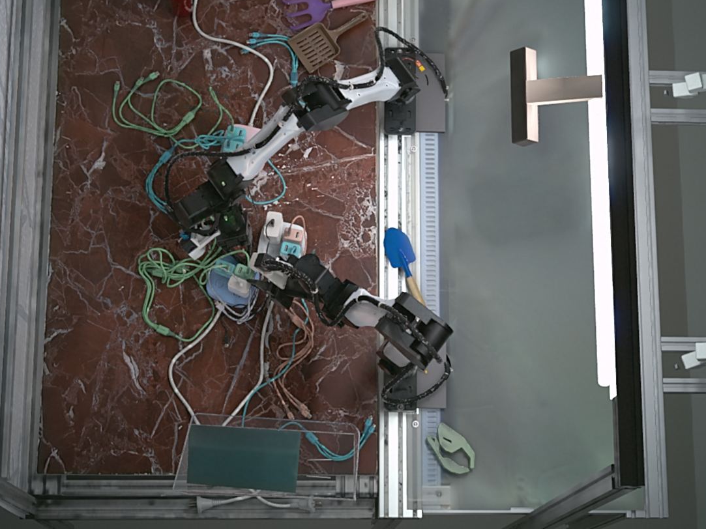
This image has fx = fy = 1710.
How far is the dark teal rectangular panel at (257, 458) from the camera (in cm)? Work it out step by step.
Actual size: about 20.7 cm
Edge pixels: (188, 453), (298, 462)
Size in the image = sqrt((298 - 188)^2 + (462 - 453)^2) = 110 px
Distance from the camera = focal length * actual size / size in the image = 1710 * 20.7 / 110 = 321.8 cm
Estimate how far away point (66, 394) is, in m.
3.560
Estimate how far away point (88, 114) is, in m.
3.716
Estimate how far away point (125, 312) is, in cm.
361.3
